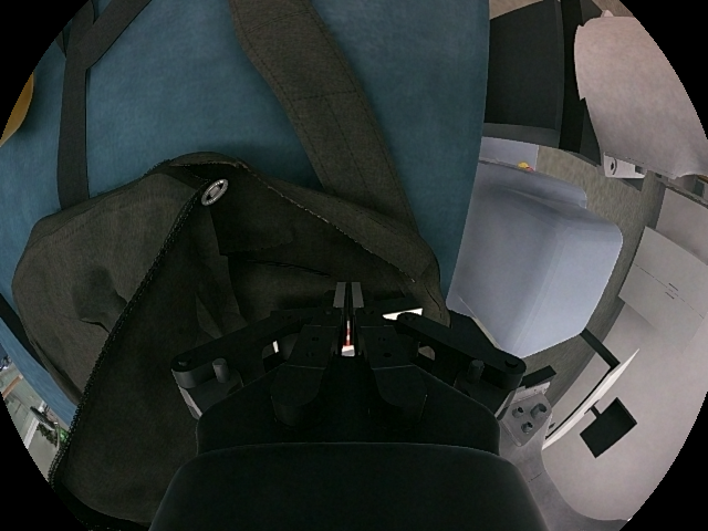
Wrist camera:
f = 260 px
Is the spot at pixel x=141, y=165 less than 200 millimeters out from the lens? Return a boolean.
True
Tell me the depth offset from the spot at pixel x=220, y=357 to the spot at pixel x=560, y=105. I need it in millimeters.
63 millimeters
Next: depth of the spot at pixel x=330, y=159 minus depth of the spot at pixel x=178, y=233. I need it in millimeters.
37 millimeters
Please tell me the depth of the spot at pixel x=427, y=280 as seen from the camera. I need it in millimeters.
169 millimeters
